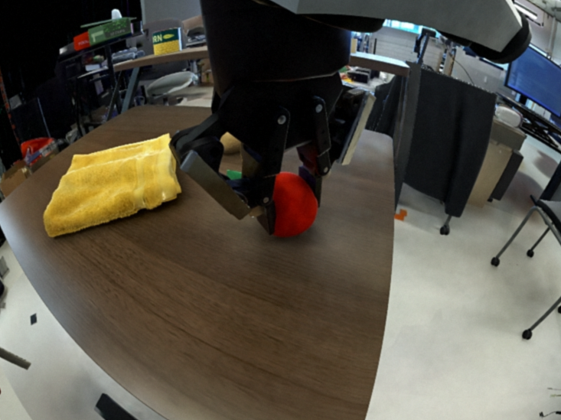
Report the point-to-point distance between the red tomato plush near [300, 217] and the yellow towel near [105, 187].

about 23.8 cm

Tell me the distance from the camera to the red tomato plush near [300, 217].

about 18.5 cm

Say whether the point at [96, 281] sits closer to the lens than the yellow towel near [105, 187] does. (Y/N)

Y

Can you tell how far the point at [483, 245] is from the camera?

about 108.7 cm

